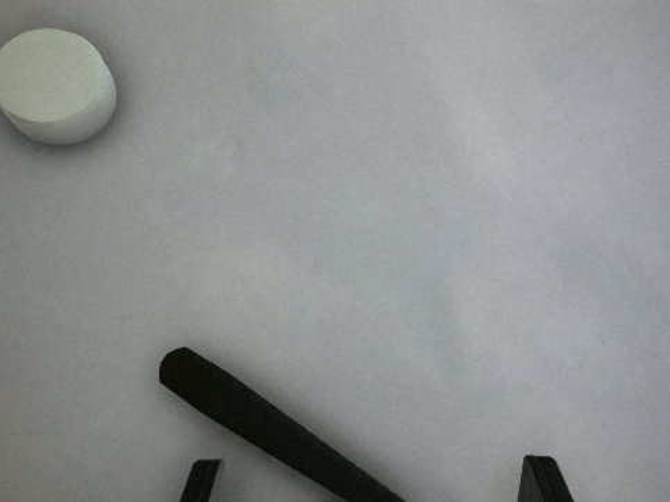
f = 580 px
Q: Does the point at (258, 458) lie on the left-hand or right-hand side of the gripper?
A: left
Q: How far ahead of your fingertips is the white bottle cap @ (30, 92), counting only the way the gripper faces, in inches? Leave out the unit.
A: 1.9
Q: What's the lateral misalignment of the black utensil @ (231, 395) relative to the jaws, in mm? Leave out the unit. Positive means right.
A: -36
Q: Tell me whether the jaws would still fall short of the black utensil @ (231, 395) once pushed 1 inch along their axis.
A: No.
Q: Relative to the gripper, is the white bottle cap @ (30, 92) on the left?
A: Yes.
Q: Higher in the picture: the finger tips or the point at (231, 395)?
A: The point at (231, 395).
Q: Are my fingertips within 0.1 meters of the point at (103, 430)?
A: Yes.
